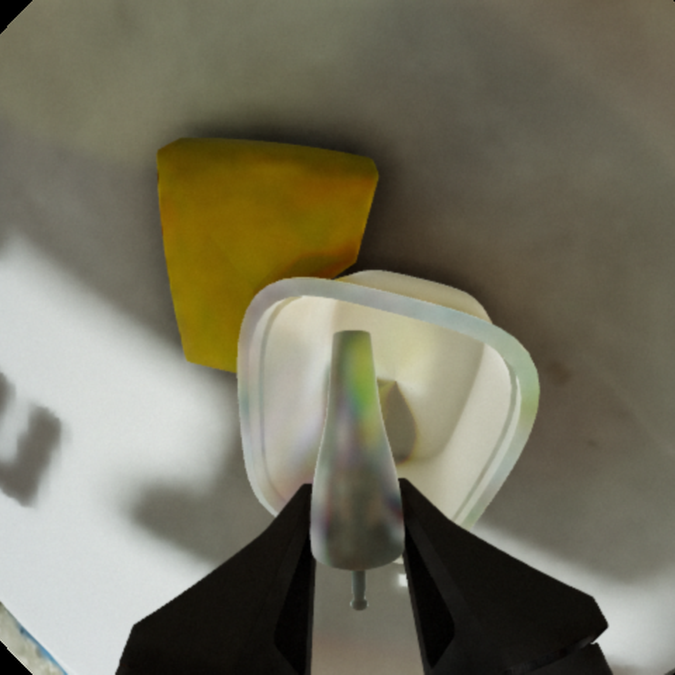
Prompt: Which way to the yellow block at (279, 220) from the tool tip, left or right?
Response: left

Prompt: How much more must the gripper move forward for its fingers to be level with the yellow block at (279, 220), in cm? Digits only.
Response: 2.6

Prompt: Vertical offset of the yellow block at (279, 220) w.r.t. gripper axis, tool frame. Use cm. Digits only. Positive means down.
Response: -8.8

